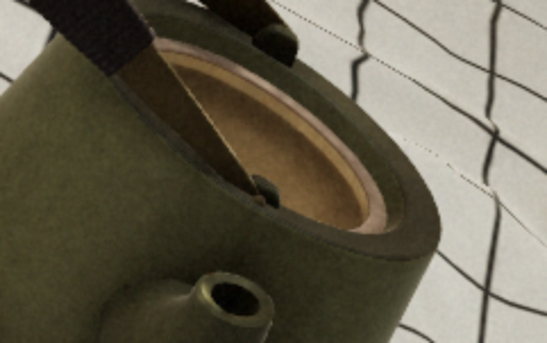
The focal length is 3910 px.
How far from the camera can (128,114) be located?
701mm

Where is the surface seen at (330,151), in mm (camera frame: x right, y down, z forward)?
(11, -4, 755)

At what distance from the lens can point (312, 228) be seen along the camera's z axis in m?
0.703

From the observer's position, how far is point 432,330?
2.730ft

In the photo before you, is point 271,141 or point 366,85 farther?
point 366,85

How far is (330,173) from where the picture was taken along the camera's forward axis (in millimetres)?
770

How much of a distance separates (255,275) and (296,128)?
0.214ft

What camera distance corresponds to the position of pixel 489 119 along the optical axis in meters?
0.976

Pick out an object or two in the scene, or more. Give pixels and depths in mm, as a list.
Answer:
- dark green kettle [194,157]: 698 mm

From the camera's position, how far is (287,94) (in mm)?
762

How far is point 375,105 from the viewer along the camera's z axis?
0.936 meters

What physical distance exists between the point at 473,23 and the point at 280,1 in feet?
0.282

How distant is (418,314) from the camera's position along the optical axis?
0.835 m

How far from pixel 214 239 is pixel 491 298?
7.28 inches

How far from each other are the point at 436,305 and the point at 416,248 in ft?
0.410

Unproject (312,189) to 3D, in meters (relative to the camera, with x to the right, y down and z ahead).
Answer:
(0.008, 0.004, 0.773)
